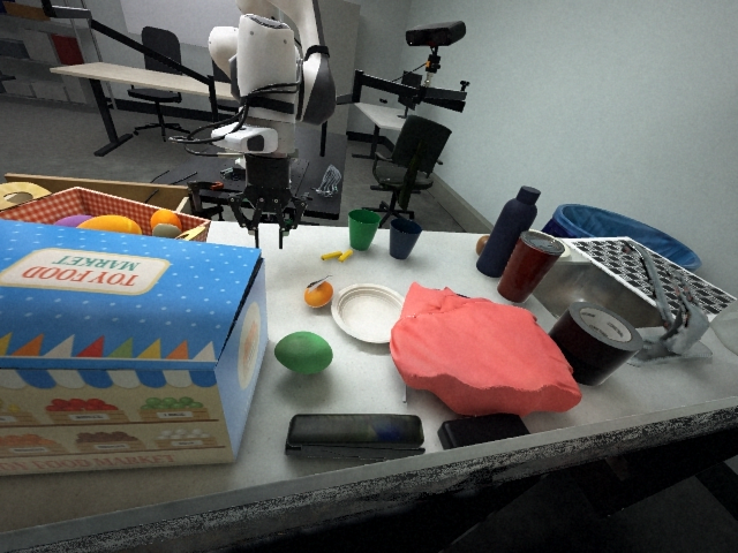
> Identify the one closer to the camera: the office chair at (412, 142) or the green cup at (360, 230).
the green cup
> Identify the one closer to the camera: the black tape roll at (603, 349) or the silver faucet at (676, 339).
the black tape roll
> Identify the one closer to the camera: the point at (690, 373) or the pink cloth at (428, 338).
the pink cloth at (428, 338)
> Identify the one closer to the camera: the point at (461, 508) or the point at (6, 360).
the point at (6, 360)
